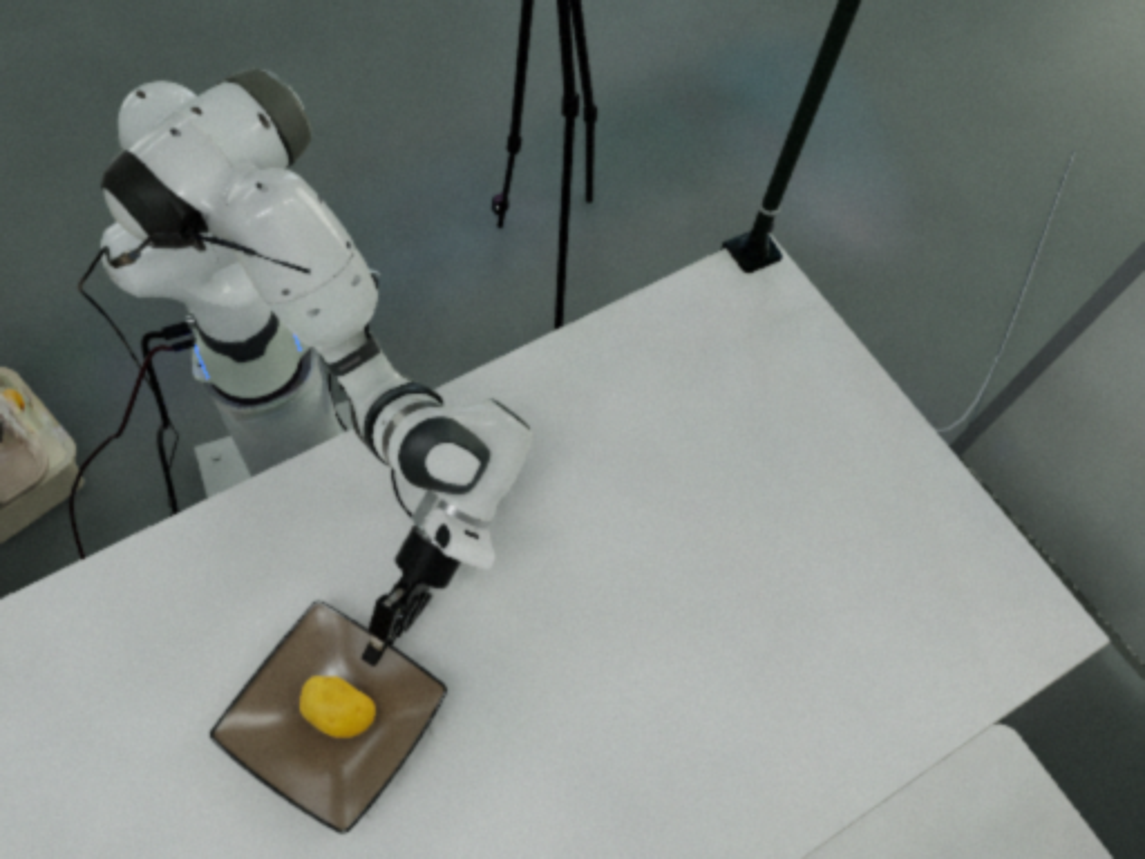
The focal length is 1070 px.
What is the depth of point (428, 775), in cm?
132.5
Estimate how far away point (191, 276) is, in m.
1.382
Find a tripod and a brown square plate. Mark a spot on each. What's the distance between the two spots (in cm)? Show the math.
Tripod: pixel (566, 61), depth: about 185.9 cm
Brown square plate: pixel (282, 766), depth: about 127.8 cm
Difference across the image: about 109.3 cm
Depth difference = 185.9 - 127.8 = 58.1 cm
Total distance = sqrt(difference across the image^2 + depth difference^2) = sqrt(109.3^2 + 58.1^2) = 123.8 cm
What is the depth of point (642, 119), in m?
2.859
